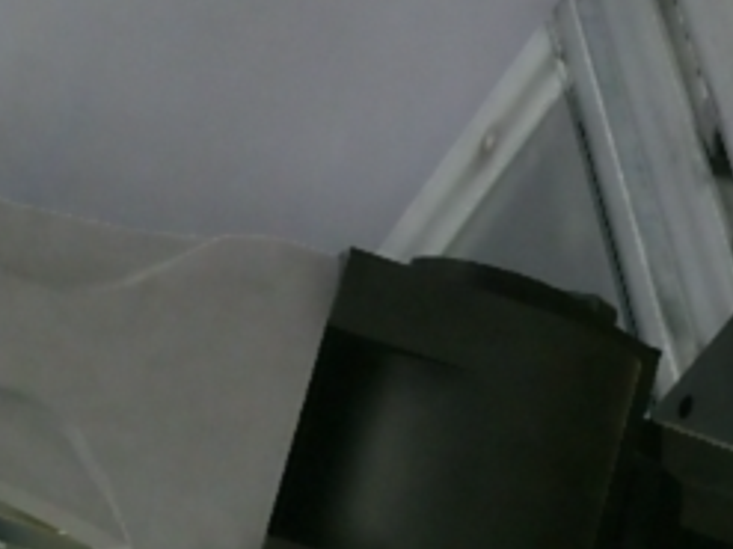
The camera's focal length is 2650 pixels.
> Judge whether the spot at pixel 271,354 lies more than 1000 millimetres away from the camera.
No.
> the camera and the spot at pixel 164,532 less than 700 millimetres apart?
Yes.
> I'd like the distance from the camera to the spot at pixel 642,360.
About 527 millimetres.
